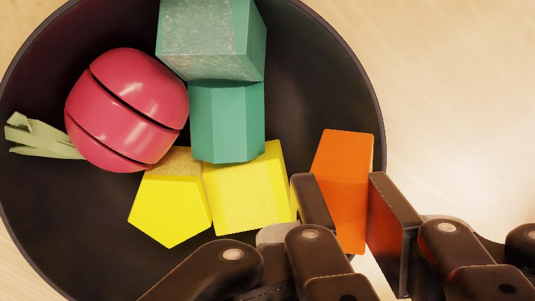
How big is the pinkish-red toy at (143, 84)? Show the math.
Real size ~ 4.7 cm
Opposite edges: (99, 55), (187, 114)
Size in the image = sqrt((187 - 99)**2 + (114 - 55)**2) = 106 px
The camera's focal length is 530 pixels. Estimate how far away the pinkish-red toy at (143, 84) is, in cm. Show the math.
Distance from the camera = focal length * real size / size in the image = 530 * 4.7 / 106 = 23.5 cm
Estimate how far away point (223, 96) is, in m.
0.243
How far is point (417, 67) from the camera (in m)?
0.290
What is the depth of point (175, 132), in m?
0.251
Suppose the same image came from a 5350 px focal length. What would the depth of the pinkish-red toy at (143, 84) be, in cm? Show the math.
Distance from the camera = focal length * real size / size in the image = 5350 * 4.7 / 106 = 237.2 cm
